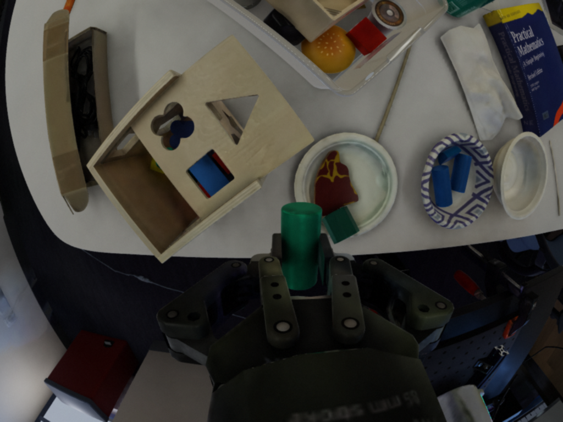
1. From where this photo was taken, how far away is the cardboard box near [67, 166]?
24.3 centimetres
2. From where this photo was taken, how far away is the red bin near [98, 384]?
107.9 centimetres
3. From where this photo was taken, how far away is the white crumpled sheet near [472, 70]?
28.2 centimetres
